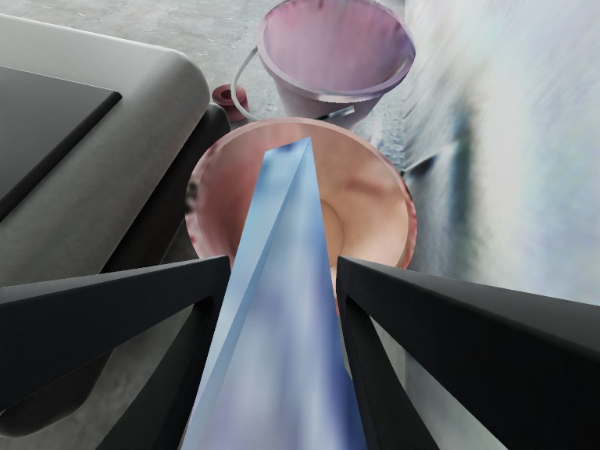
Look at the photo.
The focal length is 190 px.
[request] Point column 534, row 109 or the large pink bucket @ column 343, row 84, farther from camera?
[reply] The large pink bucket @ column 343, row 84.
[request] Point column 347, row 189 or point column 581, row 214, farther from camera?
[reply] Point column 347, row 189.
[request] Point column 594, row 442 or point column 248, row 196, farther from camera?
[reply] Point column 248, row 196.
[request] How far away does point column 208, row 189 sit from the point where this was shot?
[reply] About 22.2 cm.
